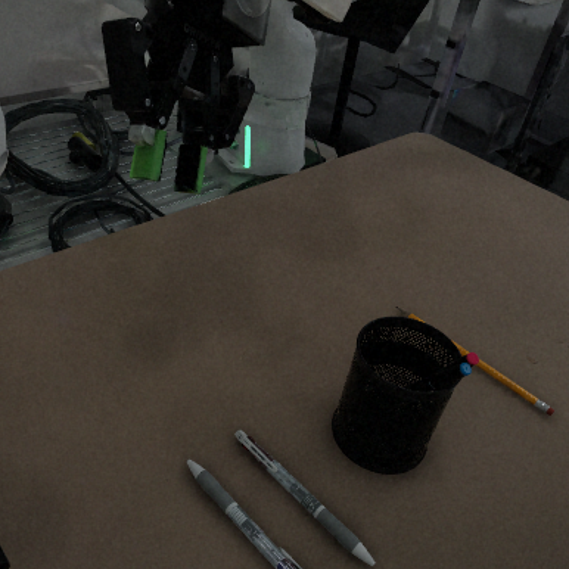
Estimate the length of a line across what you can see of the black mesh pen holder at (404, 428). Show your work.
Real span ≈ 12.7 cm
Opposite edges: (371, 471), (421, 321)
Apparent span = √((421 − 371)² + (471 − 321)²) = 158 px
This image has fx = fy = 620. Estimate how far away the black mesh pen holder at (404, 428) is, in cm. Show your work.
Distance = focal length × real span / apparent span = 620 × 12.7 / 158 = 49.8 cm
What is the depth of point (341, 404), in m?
0.51
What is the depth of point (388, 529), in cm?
46.0
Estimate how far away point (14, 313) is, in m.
0.58
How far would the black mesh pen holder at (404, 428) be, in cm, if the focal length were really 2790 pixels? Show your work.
Distance = focal length × real span / apparent span = 2790 × 12.7 / 158 = 224.3 cm
